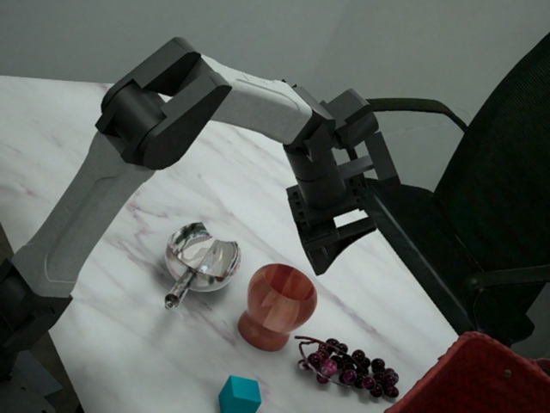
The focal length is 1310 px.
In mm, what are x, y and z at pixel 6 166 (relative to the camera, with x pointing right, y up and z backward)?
(-390, 58, -1900)

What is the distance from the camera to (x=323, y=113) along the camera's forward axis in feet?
5.254

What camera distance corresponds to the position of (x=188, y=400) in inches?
65.26

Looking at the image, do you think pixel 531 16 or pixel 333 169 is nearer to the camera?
pixel 333 169

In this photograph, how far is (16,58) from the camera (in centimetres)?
303.1

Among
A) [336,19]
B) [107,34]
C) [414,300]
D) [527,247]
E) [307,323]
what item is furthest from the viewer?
[336,19]

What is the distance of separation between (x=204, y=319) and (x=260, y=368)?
0.106 metres

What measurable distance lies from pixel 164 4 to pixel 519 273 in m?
1.184

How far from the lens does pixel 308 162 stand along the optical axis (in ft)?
5.426

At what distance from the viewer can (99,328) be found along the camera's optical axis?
1697 mm

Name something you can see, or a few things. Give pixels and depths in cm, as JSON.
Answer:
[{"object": "metal scoop", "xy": [208, 273], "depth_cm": 187.5}, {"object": "teal cube", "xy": [241, 395], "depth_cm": 164.1}, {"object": "dark purple grapes", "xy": [377, 384], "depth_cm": 181.3}, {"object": "reddish-pink cup", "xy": [265, 315], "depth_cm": 175.5}]

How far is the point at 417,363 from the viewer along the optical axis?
1.922m

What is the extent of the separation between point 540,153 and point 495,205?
0.461 feet

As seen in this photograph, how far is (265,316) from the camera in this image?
175.7 cm

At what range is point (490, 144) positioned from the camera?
2706mm

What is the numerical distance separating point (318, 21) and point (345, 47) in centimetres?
9.8

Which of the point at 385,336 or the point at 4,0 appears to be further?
the point at 4,0

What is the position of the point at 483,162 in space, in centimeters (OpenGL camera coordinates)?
(43.2, 9.2, -271.1)
